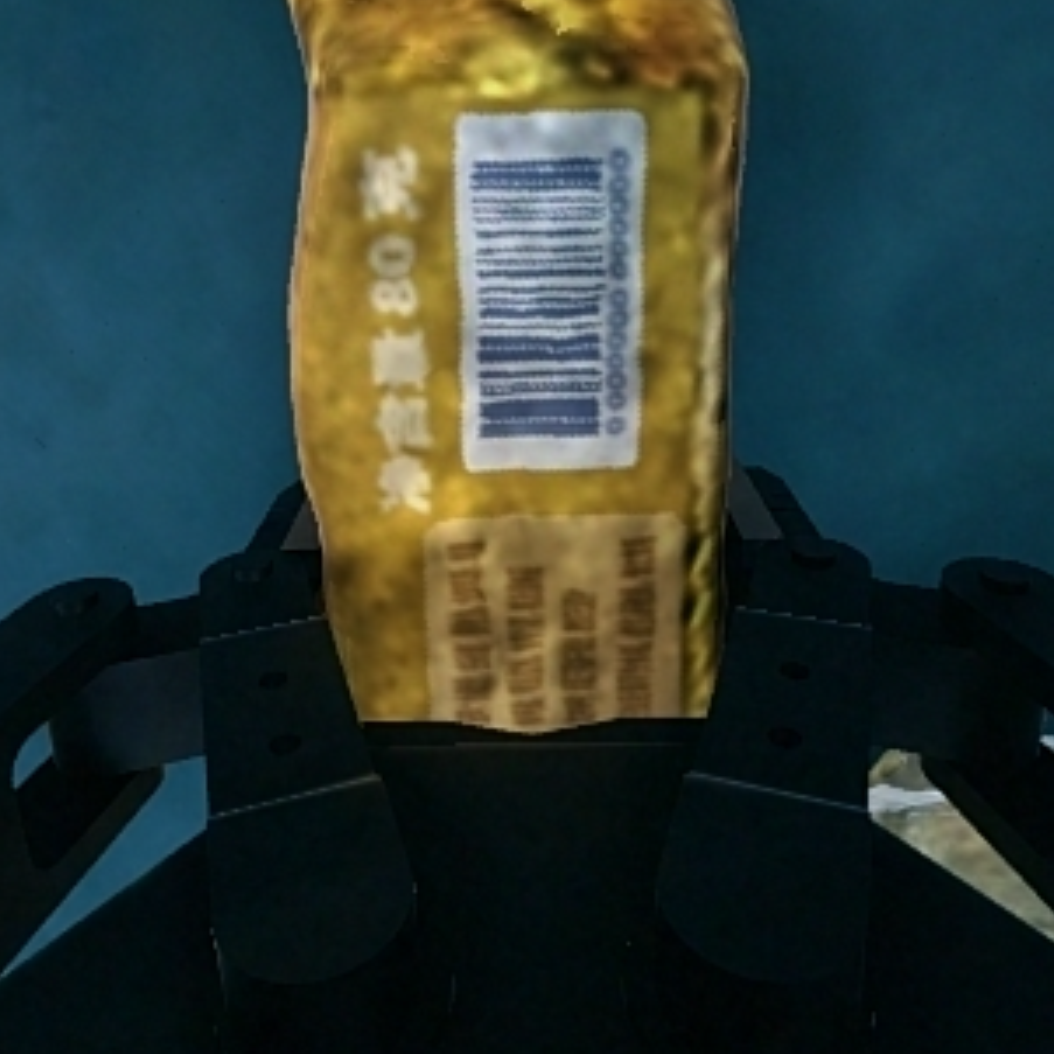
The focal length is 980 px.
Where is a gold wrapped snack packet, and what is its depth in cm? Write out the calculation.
Pixel: (583, 376)
Edge pixels: (294, 245), (738, 214)
Size in the image = √((738 − 294)² + (245 − 214)²) = 445 px
Actual size ≈ 4.7 cm
Distance = focal length × actual size / size in the image = 980 × 4.7 / 445 = 10.4 cm
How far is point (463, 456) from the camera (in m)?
0.11
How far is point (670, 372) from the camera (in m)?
0.11
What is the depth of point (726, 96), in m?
0.10
